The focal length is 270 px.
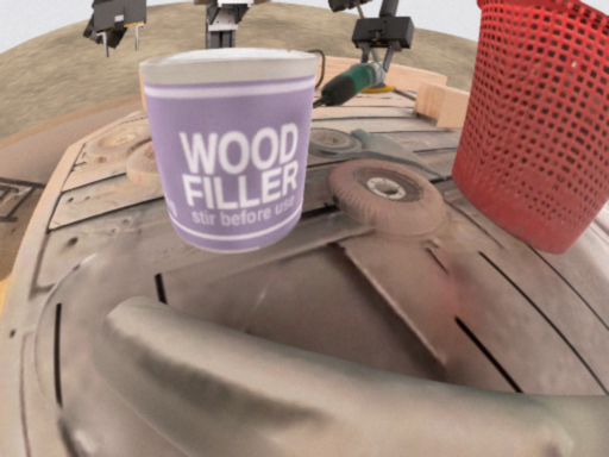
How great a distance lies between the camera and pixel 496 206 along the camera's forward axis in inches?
8.86

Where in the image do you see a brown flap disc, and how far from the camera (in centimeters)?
[416,218], 20.6 centimeters

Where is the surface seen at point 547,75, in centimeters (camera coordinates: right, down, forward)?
(19.6, -12.3, 12.9)

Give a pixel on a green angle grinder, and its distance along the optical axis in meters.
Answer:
[358,74], 0.495 meters

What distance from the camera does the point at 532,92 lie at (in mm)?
149

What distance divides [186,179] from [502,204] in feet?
0.899

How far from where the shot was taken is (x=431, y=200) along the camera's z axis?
226mm

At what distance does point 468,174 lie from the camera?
0.256 metres

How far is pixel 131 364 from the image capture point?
0.066 meters

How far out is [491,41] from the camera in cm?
17.2

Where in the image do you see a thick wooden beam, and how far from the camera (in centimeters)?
[446, 111], 46.2 centimeters

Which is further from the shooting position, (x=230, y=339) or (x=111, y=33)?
(x=111, y=33)

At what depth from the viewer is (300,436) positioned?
0.173 ft

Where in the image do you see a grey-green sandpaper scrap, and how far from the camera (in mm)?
(377, 141), 331 mm

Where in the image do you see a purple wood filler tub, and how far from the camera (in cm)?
[202,110], 11.1 cm

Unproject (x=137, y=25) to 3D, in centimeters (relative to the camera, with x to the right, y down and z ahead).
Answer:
(-46.8, -56.8, 50.2)

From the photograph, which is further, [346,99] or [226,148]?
[346,99]

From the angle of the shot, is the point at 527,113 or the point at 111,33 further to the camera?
the point at 111,33

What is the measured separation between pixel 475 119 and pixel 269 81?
235mm

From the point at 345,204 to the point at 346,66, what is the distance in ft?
1.868

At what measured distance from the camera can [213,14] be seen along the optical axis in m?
0.823

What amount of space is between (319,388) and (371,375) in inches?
0.74
